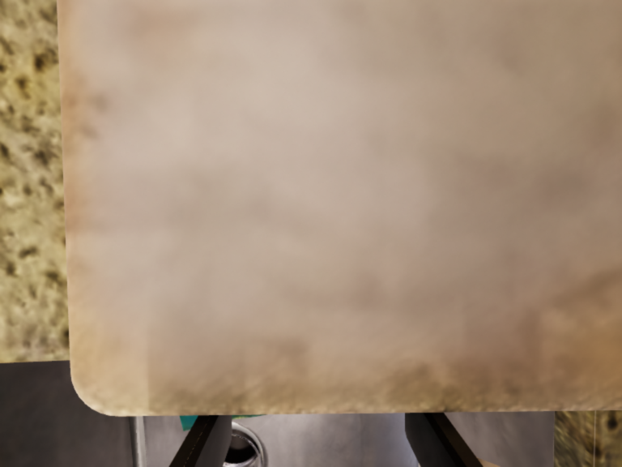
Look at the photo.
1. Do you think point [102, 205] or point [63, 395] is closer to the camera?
point [102, 205]
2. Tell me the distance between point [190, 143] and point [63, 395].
roughly 303mm
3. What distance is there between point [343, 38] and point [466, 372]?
roughly 119mm
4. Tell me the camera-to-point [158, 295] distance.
roughly 64mm
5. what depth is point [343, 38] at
roughly 62mm
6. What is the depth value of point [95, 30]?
roughly 61mm
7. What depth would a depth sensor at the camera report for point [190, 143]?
roughly 62mm
